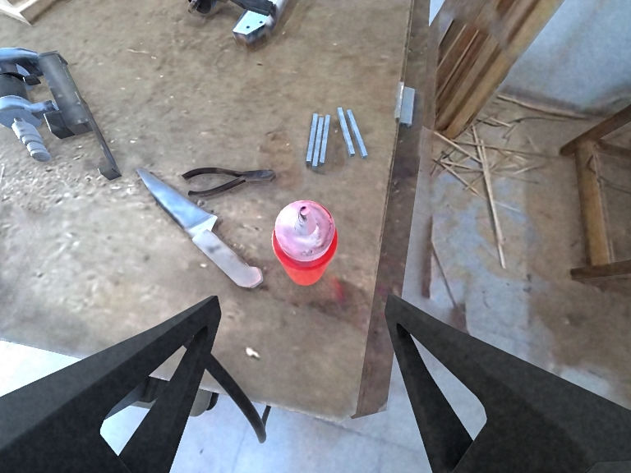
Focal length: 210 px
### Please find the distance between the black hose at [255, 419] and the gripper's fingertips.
Close to 25.3 cm.

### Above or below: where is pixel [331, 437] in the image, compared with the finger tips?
Pixel [331, 437] appears below the finger tips in the image.

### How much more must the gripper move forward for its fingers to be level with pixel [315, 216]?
Something like 5.7 cm.

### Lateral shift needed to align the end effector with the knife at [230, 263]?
About 11.3 cm to the left.

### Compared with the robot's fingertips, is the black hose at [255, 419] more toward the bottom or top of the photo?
The black hose at [255, 419] is nearer the bottom of the photo than the robot's fingertips.

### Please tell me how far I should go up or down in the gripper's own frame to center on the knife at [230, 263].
Shift 8.5 cm down.

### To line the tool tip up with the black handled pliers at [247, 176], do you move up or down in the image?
Move the hand up.

